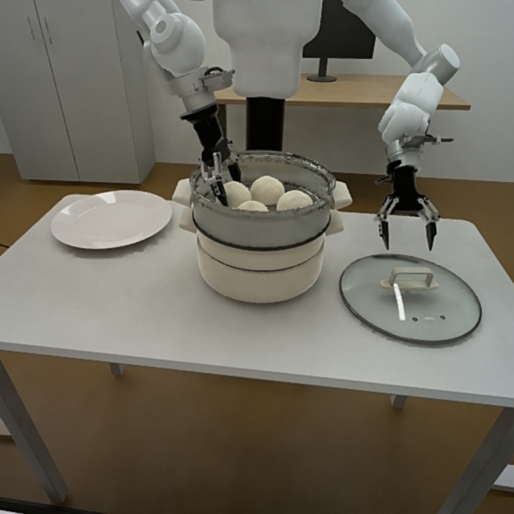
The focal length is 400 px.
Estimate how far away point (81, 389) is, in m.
1.536
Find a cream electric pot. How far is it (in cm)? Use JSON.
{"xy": [244, 269], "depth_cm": 78.7}
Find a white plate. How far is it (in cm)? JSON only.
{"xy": [113, 221], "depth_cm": 109.8}
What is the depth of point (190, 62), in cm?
71.3
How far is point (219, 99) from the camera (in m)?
2.232
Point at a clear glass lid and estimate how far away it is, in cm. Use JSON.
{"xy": [402, 314], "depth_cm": 77.9}
